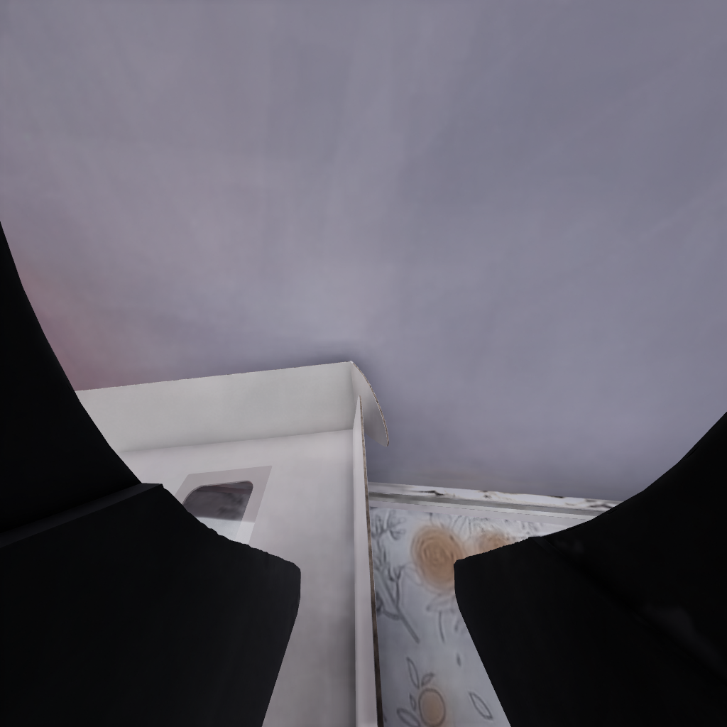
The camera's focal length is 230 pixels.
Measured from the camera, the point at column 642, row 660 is 1.0 in away.
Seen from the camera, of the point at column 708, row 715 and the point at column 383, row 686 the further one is the point at column 383, row 686.
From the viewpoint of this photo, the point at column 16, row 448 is 0.7 in away.
